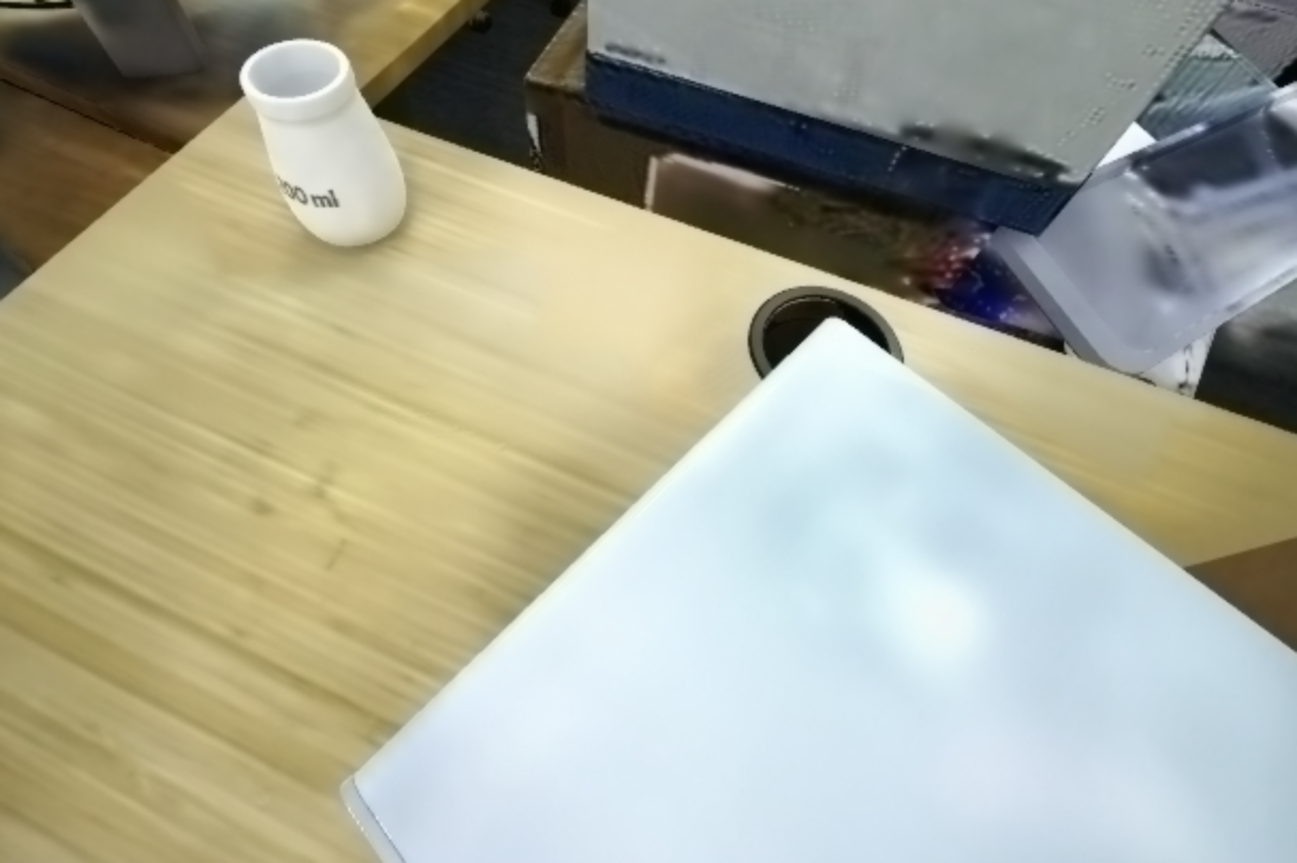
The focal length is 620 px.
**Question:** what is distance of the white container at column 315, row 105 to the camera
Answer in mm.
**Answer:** 310 mm

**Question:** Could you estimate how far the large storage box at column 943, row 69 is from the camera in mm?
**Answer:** 519 mm

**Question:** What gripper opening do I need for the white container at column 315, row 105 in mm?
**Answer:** 61 mm

